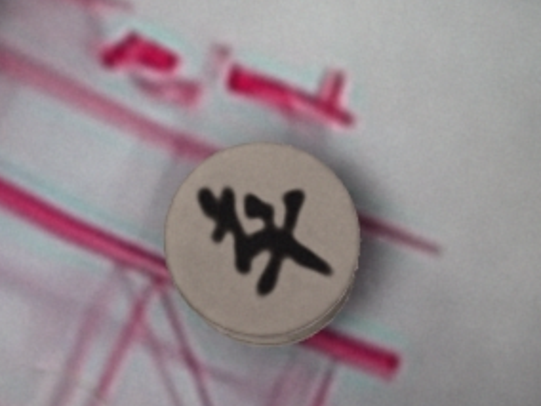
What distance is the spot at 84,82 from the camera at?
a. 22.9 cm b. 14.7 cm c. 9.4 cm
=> b
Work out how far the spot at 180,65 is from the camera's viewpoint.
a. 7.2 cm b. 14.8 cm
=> b
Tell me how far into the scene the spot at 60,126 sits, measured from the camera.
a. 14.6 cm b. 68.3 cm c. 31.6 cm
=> a
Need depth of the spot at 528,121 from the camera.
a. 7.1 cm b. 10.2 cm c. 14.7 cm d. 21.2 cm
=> c
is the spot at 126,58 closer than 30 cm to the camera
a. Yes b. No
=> a
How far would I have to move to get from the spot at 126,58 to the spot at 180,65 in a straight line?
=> 0.9 cm.
